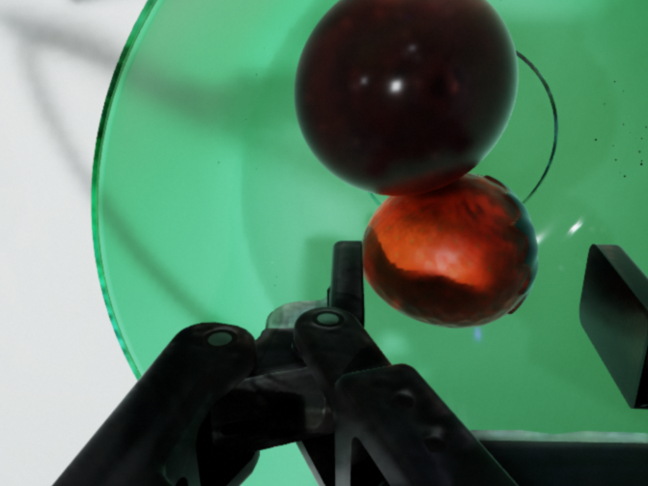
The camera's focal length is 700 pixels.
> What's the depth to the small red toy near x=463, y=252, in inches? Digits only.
6.6
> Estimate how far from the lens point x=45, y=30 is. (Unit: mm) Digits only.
195
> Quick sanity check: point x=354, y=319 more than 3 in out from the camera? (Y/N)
Y
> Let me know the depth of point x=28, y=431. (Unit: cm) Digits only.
25.1
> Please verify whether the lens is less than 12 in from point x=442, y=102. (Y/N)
Y
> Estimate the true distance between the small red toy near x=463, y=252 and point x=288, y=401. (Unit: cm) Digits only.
6.5
